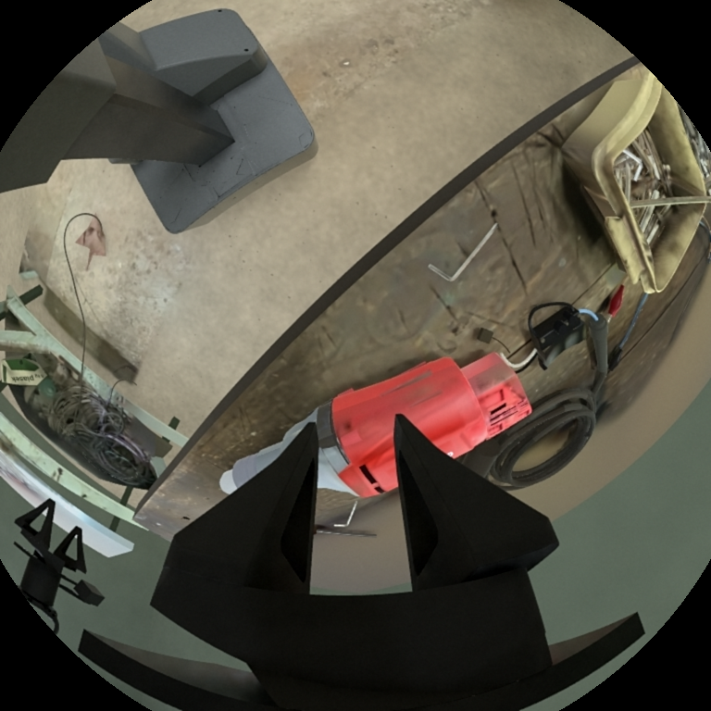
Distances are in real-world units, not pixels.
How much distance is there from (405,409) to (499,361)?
0.082 m

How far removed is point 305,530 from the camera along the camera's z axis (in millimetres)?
86

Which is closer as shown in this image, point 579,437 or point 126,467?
point 579,437

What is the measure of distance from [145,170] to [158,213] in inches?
5.77

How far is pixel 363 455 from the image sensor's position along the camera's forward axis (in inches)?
7.09

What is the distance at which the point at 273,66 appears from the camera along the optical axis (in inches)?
16.77

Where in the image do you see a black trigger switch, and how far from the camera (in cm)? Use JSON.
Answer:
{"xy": [562, 323], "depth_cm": 18.7}

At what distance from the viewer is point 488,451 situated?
0.857ft

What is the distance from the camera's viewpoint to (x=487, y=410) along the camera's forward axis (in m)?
0.189

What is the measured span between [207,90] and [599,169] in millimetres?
776

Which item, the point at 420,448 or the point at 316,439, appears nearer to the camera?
the point at 420,448

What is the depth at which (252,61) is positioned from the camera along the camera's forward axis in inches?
14.30

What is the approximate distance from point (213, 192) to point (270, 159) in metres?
0.178

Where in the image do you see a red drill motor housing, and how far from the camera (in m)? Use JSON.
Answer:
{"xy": [436, 386], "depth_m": 0.180}

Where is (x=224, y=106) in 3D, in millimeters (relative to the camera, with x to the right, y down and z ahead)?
(-342, -652, 475)

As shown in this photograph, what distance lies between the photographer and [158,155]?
1.172ft

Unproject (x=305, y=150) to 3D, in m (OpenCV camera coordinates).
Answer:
(-0.126, -0.521, 0.578)

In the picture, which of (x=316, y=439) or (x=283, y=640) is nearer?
(x=283, y=640)

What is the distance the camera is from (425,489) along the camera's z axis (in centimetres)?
6.6
